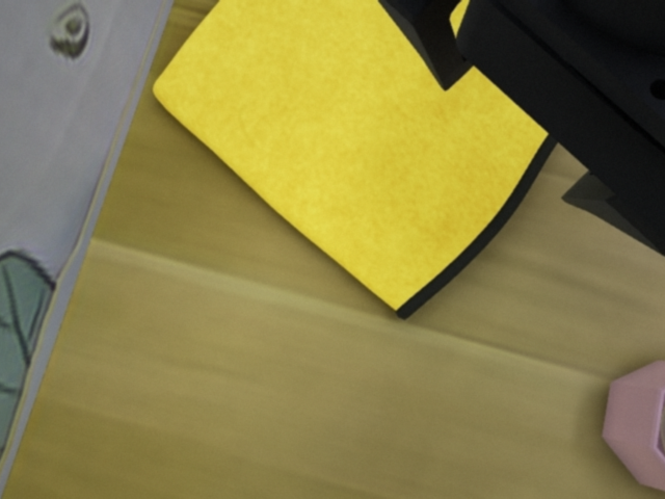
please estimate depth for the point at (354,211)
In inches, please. 9.7 in
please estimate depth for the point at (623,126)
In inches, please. 4.9 in
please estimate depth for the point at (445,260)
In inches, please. 9.6 in
